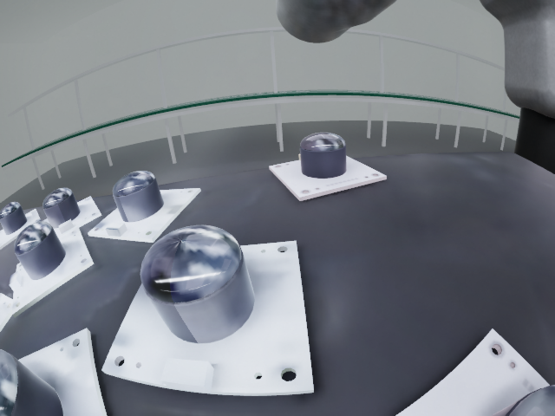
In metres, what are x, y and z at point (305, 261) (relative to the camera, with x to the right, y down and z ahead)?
(0.007, 0.014, 0.062)

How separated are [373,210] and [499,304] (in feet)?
0.171

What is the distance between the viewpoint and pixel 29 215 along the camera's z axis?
0.371 feet

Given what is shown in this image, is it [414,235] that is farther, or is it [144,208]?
[144,208]

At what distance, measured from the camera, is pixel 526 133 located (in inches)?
8.89

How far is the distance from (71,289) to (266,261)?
6.7cm

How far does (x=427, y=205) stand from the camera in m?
0.078

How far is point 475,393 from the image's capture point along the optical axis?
0.022 m

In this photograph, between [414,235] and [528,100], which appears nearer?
[414,235]

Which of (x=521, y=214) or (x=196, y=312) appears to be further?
(x=521, y=214)

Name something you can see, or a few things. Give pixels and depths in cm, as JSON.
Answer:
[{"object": "domed module", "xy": [225, 306], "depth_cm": 3.9}, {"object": "white circuit board", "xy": [314, 163], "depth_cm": 10.0}]

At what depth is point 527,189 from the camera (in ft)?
0.255

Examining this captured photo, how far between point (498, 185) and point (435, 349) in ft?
0.337

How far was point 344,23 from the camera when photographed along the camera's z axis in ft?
0.466

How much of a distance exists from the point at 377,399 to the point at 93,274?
86mm

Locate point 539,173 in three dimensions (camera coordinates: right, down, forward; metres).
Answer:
(0.174, -0.023, 0.092)

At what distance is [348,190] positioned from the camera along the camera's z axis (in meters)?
0.096

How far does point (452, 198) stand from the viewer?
80mm
